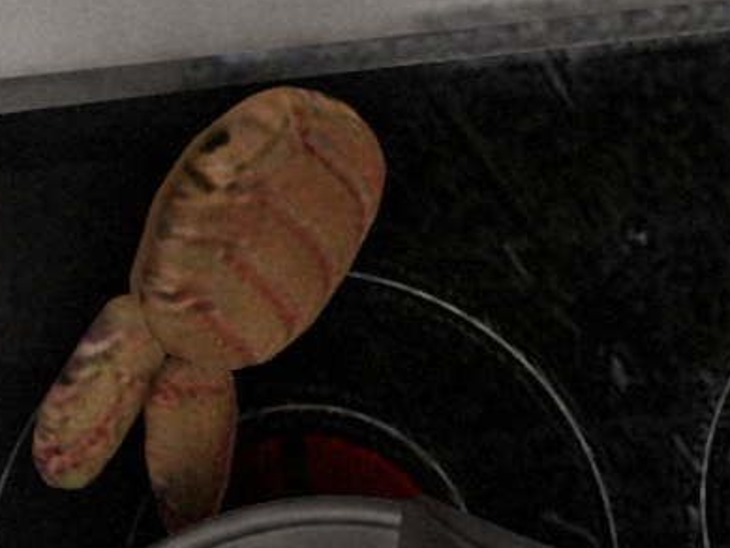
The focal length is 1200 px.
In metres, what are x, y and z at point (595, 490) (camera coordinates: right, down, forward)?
(0.039, 0.037, 0.205)

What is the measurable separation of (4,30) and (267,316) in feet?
0.232

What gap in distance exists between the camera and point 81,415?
0.186 metres

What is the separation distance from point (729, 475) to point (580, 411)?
0.028 meters

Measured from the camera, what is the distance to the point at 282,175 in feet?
0.602

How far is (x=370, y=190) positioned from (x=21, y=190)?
59 mm

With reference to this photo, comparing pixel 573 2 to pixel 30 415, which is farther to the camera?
pixel 573 2

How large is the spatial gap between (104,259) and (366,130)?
0.162 feet

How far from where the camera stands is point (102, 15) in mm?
207

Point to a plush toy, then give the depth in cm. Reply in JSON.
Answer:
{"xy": [282, 233], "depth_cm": 18.4}

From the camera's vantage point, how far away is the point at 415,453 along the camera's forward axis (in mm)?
202

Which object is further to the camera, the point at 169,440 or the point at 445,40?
the point at 445,40

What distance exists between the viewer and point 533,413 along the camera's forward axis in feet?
0.674

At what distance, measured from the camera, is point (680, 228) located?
0.211m

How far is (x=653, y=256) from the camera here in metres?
0.210

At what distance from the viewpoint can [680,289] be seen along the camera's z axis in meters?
0.210

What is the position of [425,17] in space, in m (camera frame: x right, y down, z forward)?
(0.010, -0.045, 0.213)
